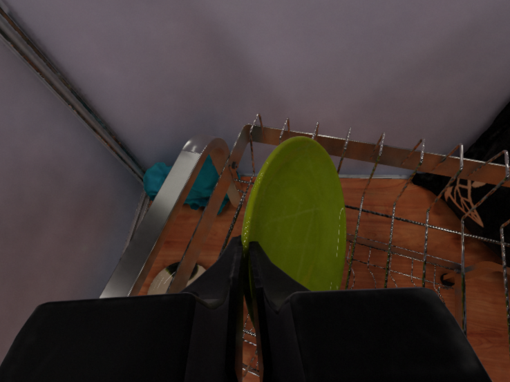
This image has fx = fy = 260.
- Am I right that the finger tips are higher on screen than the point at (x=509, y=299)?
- Yes
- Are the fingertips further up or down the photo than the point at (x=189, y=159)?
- Down
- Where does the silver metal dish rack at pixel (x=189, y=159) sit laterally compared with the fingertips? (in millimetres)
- Left: 44 millimetres
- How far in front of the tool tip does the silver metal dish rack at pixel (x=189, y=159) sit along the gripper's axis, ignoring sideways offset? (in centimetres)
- 8.5 centimetres
